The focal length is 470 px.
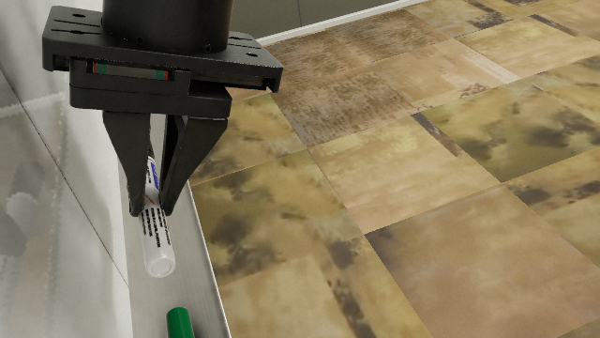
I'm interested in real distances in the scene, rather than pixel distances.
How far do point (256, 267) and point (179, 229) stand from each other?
1054mm

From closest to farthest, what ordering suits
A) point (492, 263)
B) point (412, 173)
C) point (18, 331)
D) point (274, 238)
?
1. point (18, 331)
2. point (492, 263)
3. point (274, 238)
4. point (412, 173)

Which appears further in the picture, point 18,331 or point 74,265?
point 74,265

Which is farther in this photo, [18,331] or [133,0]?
[133,0]

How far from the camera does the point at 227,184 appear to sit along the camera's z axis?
5.606 ft

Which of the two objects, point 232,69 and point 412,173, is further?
point 412,173

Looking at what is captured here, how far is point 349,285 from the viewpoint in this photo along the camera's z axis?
4.259 feet

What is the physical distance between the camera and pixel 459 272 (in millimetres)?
1285

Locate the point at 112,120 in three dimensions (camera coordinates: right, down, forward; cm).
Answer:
(-8.1, -2.1, 20.0)

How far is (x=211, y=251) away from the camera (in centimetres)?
146.5

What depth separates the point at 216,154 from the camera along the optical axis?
1.86 m

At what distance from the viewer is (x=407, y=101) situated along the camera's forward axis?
1.98 metres

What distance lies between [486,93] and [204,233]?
1.28 meters

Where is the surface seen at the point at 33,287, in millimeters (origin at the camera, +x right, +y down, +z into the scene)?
(-100, 44, 175)

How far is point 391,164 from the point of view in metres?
1.68

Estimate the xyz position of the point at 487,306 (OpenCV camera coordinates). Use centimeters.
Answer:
(48.1, 35.2, 119.5)

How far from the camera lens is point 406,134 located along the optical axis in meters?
1.80

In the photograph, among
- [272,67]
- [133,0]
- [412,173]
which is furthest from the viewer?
[412,173]

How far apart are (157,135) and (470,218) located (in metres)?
1.18

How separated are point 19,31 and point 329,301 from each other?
1119 mm

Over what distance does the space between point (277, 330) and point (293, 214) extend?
42.6 centimetres

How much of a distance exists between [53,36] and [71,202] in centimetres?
10.7

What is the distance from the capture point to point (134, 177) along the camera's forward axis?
0.23 metres
